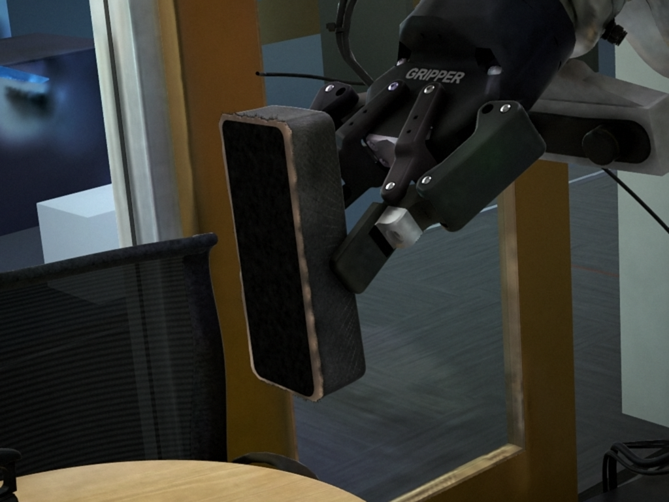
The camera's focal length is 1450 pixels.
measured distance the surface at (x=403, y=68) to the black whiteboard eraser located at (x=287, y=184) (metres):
0.12
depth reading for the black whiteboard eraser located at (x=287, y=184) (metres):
0.62
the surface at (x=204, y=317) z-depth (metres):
2.13
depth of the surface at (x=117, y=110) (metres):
2.26
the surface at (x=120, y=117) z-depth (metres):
2.26
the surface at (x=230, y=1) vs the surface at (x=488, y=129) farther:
surface at (x=230, y=1)
